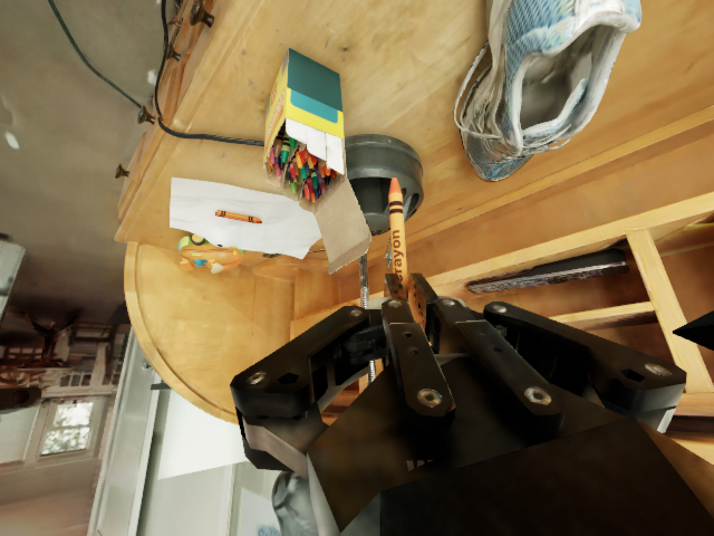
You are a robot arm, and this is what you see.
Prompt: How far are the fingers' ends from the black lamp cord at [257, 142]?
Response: About 30.8cm.

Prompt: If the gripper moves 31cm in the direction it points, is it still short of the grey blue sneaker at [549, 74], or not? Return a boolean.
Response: false

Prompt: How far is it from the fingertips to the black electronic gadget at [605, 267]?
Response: Estimated at 32.4cm.

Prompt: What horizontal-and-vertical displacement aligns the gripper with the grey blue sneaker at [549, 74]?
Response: 17.4cm to the right and 14.8cm up.

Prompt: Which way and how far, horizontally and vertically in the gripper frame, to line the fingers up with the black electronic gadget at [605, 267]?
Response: It's 27.6cm to the right and 5.0cm down in the gripper's frame.

